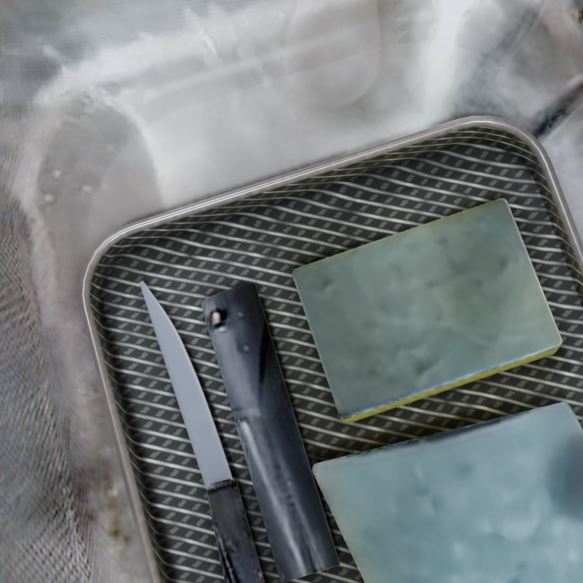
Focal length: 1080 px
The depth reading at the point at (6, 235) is 49.7 cm.
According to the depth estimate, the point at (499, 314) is 47.8 cm from the camera.
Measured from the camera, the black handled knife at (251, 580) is 47.0 cm away.
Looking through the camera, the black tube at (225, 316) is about 49.7 cm away.
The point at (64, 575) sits 44.0 cm from the camera.
